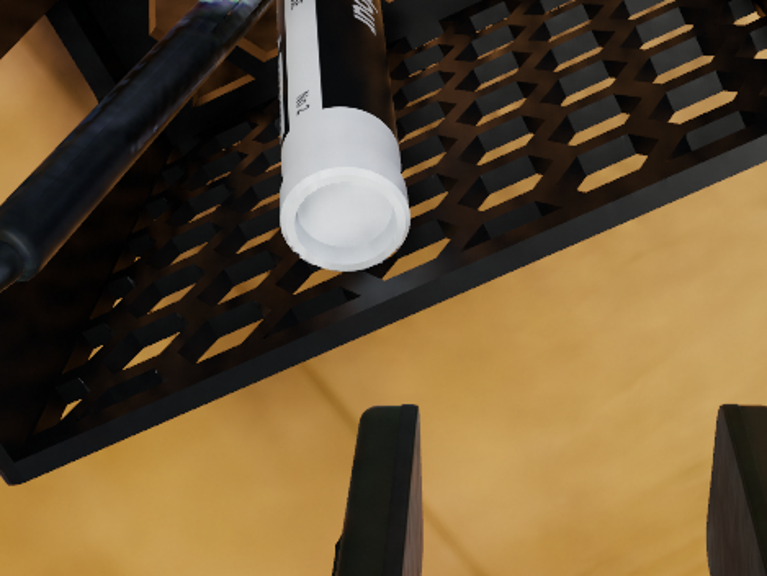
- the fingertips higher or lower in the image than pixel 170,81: lower
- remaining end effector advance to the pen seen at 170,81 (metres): 0.096
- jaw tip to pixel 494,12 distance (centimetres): 15.4
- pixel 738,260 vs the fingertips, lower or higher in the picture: higher
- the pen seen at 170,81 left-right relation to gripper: left
